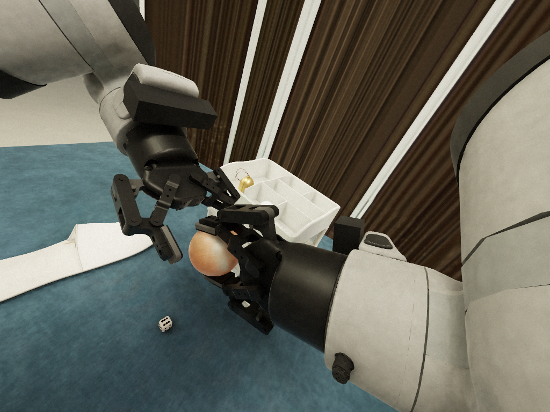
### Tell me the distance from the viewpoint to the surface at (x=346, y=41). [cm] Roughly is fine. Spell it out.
seventy-seven centimetres

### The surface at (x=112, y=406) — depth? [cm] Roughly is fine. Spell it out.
twenty-four centimetres

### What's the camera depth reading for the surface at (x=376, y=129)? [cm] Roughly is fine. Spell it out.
seventy-six centimetres

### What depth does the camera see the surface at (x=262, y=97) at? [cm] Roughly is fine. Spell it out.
one hundred four centimetres

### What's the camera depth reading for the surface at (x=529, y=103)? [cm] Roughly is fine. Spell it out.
seven centimetres

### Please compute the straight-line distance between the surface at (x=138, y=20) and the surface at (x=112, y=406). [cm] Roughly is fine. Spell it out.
forty-five centimetres

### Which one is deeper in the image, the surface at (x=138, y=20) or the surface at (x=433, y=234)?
the surface at (x=433, y=234)

